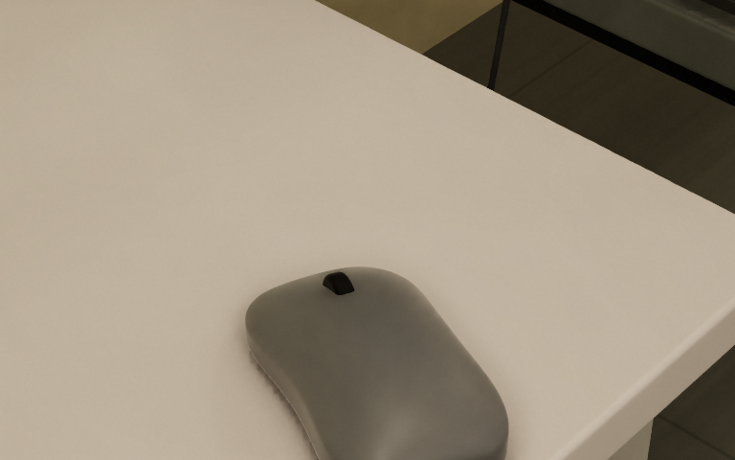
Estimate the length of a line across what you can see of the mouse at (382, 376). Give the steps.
Physical size ≈ 6.0 cm
Edge pixels: (303, 427), (452, 332)
Size in the image = √((452 − 303)² + (427 − 332)²) = 177 px
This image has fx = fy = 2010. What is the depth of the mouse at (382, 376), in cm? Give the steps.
Depth = focal length × physical size ÷ size in the image = 2010 × 6.0 ÷ 177 = 68.1 cm
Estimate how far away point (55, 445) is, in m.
0.69
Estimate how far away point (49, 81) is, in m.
0.85
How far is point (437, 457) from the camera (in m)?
0.66
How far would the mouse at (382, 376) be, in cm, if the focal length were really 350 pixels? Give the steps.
Depth = focal length × physical size ÷ size in the image = 350 × 6.0 ÷ 177 = 11.9 cm
